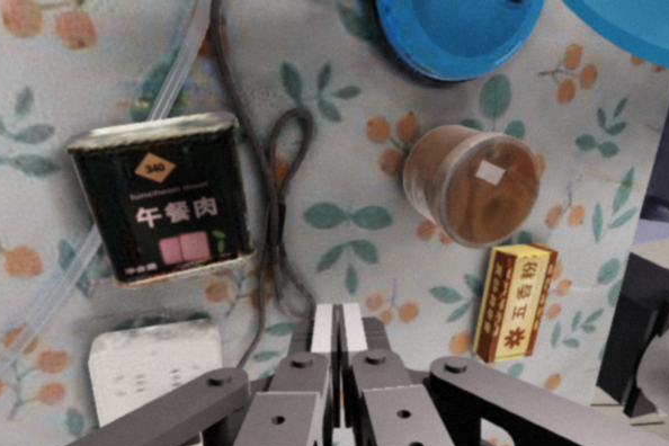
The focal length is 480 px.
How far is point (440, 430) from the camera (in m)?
0.080
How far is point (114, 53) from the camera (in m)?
0.294
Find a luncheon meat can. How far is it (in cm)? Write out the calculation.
Position in the image: (159, 189)
Edge pixels: (148, 122), (174, 279)
Size in the image = √((174 − 148)² + (279 − 122)²) = 159 px
Real size ≈ 9.6 cm
Distance from the camera = focal length × real size ÷ size in the image = 480 × 9.6 ÷ 159 = 29.0 cm
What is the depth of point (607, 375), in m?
0.646
